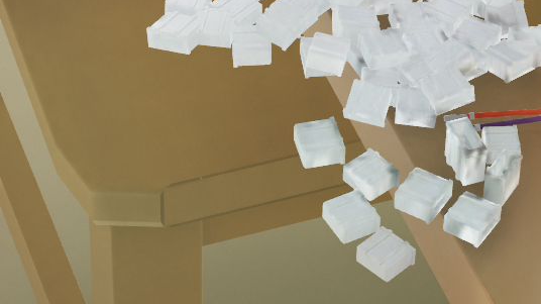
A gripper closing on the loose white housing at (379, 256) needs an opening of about 11 millimeters.
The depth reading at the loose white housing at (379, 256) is 563 millimeters.
